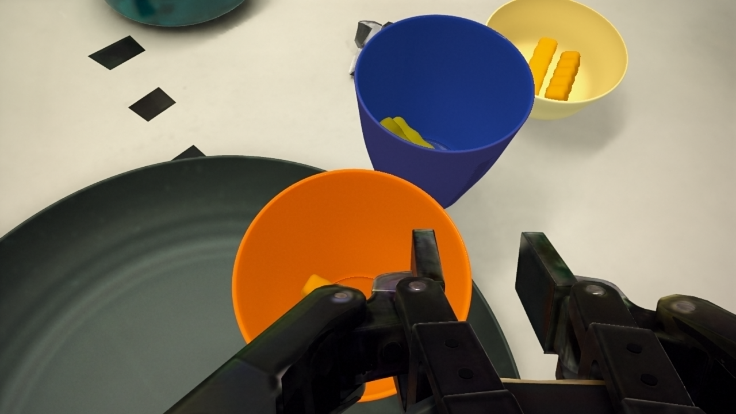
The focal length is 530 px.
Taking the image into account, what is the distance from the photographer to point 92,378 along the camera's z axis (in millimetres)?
230

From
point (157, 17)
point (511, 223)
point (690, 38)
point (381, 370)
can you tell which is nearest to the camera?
point (381, 370)

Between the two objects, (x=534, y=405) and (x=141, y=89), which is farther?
(x=141, y=89)

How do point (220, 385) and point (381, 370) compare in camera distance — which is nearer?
point (220, 385)

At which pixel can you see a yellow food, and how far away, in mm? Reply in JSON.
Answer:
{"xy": [567, 77], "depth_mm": 298}

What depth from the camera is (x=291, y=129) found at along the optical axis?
12.13 inches

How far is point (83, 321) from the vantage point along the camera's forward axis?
0.793 ft

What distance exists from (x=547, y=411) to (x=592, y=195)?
0.23 m

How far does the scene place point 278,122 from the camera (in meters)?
0.31

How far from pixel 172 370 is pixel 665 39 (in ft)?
1.19

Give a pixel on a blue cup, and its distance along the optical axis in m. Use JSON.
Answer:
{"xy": [453, 77], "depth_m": 0.270}

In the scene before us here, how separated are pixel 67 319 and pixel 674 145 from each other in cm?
33.9

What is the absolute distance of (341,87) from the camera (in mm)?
325

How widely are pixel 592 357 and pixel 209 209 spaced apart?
20.3 cm

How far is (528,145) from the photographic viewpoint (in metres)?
0.31

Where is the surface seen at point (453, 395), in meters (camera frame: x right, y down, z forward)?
(0.014, 0.030, 0.084)

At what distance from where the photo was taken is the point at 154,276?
0.25 metres

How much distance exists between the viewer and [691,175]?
0.30 meters

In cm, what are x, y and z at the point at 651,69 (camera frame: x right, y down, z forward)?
(18.3, -8.9, 34.0)
